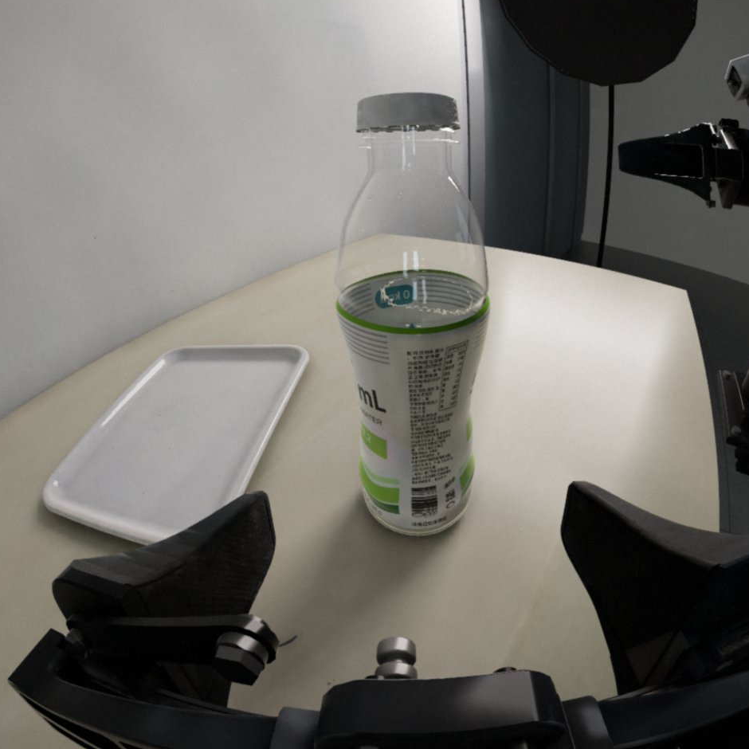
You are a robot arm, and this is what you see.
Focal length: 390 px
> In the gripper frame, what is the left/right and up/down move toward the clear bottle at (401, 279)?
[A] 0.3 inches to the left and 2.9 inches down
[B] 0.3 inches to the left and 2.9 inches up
[B]
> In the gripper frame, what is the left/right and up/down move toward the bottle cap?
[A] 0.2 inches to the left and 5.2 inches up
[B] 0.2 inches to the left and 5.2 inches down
[A]
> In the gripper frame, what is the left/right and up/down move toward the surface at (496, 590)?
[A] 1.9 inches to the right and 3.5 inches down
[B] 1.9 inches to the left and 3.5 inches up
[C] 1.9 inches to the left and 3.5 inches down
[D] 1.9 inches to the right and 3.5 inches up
[A]
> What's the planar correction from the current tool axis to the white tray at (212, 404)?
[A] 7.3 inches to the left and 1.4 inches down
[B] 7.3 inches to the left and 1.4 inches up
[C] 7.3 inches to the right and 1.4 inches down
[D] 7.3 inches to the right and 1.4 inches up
[A]
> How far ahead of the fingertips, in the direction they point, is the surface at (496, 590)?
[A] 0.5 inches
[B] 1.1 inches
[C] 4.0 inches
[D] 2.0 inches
[D]
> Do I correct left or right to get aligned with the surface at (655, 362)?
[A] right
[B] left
[A]
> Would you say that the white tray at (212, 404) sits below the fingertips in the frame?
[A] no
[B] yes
[A]
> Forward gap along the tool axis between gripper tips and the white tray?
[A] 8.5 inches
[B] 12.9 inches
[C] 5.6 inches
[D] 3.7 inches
[A]
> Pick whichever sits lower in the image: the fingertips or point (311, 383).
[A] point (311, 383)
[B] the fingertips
[B]
